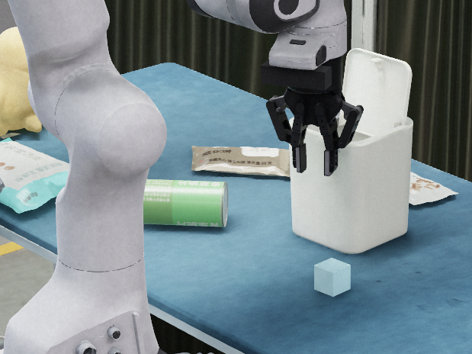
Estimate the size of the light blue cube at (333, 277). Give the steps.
Actual size ≈ 4.9 cm
Opposite edges: (314, 277), (350, 277)
Apparent size = 350 − 314 = 36 px
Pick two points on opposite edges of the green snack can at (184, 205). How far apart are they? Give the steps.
Actual size ≈ 6.5 cm
Opposite edges: (184, 225), (186, 180)
Apparent size = √((186 − 184)² + (225 − 180)²) = 45 px
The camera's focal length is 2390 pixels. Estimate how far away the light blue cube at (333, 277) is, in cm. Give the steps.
Depth = focal length × actual size / apparent size = 2390 × 4.9 / 36 = 325.3 cm
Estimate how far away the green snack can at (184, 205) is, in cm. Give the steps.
Depth = focal length × actual size / apparent size = 2390 × 6.5 / 45 = 345.2 cm
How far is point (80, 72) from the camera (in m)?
2.95
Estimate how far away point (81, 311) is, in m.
3.00
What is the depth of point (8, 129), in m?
3.83
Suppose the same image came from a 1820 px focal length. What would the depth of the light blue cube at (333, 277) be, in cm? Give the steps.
Depth = focal length × actual size / apparent size = 1820 × 4.9 / 36 = 247.7 cm
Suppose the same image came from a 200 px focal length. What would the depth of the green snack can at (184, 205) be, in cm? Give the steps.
Depth = focal length × actual size / apparent size = 200 × 6.5 / 45 = 28.9 cm
